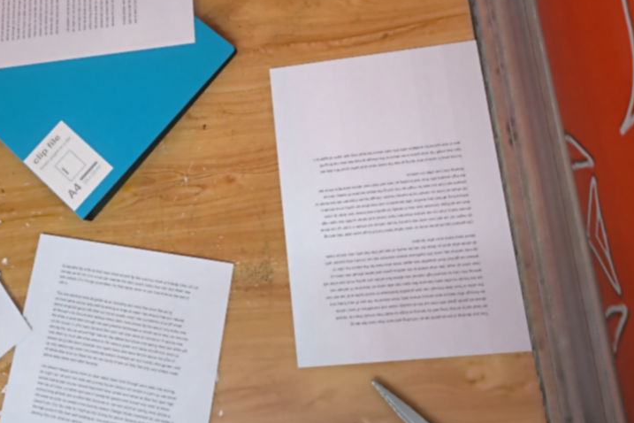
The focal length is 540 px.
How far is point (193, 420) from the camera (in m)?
0.511
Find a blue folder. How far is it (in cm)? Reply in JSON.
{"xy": [94, 136], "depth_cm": 56.3}
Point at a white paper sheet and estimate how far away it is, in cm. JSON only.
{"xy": [421, 247], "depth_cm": 51.2}
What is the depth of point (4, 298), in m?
0.559
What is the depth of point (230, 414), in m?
0.510
